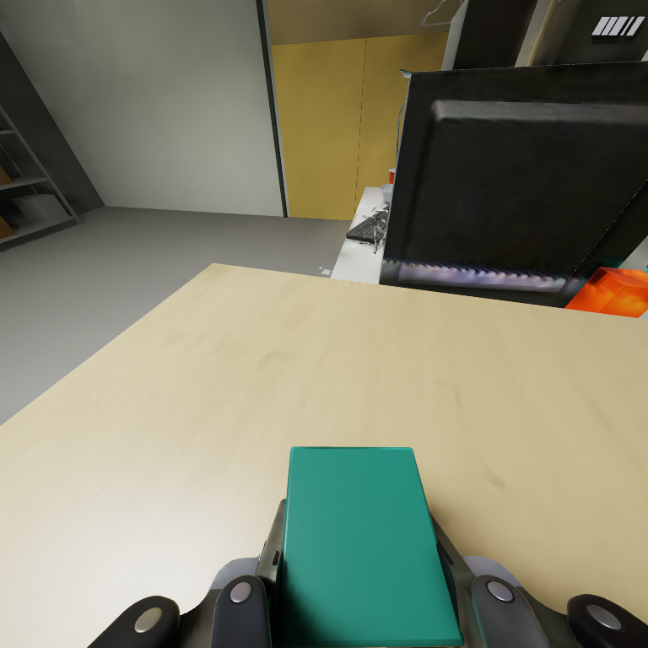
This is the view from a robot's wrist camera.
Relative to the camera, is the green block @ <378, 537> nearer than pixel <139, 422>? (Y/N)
Y

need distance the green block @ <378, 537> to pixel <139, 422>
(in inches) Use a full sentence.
A straight line from the green block @ <378, 537> to pixel <139, 422> would be 8.8 in long.

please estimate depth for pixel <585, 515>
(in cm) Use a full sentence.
Along the camera's viewing axis, pixel <585, 515> is 15.5 cm out.

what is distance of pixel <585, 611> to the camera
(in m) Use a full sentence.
From the lens, pixel <585, 611> is about 0.053 m away.

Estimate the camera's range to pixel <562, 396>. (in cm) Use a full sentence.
The camera sees pixel <562, 396> at a depth of 22.0 cm.

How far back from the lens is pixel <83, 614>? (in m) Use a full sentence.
Seen from the camera, pixel <83, 614> lies at a depth of 0.127 m.

